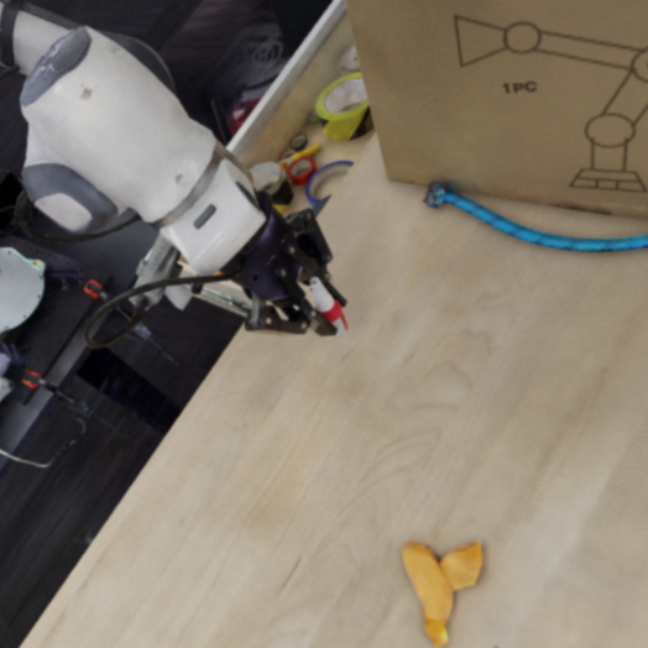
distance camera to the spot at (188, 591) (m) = 0.522
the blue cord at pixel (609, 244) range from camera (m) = 0.625
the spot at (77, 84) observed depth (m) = 0.335
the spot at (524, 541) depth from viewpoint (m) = 0.501
